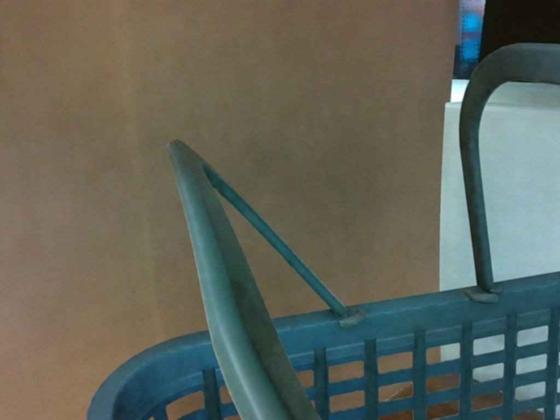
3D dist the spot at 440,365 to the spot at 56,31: 13.6 inches
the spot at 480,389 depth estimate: 15.9 inches
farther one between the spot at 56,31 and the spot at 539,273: the spot at 539,273
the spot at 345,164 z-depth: 22.8 inches
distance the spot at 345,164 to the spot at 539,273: 10.2 inches
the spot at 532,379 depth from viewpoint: 16.3 inches
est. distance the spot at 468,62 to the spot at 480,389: 16.5 inches
